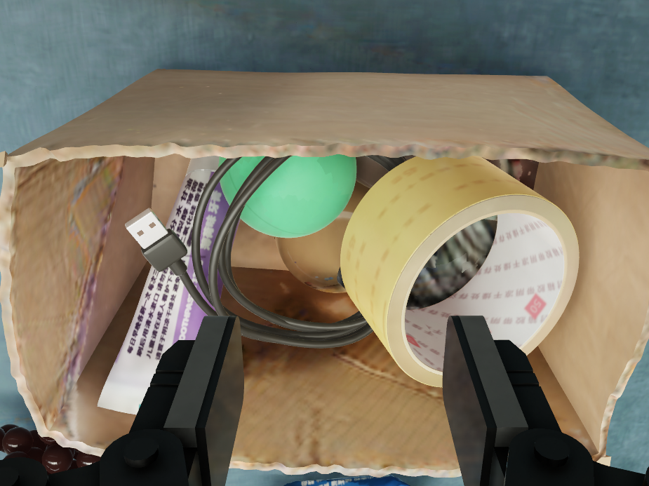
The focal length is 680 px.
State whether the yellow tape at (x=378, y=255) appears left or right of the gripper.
right
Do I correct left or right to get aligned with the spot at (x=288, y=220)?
left
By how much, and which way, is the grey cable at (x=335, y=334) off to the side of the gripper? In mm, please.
2 left
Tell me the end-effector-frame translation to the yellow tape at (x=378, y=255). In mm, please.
16 right, 38 down, 128 forward
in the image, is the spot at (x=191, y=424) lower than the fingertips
yes
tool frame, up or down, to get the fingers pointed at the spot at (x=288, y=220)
down
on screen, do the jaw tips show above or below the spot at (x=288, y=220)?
below
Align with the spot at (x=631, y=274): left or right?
right
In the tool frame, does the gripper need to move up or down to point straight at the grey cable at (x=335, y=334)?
down
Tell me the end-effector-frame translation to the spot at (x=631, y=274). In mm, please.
111 right, 38 down, 111 forward
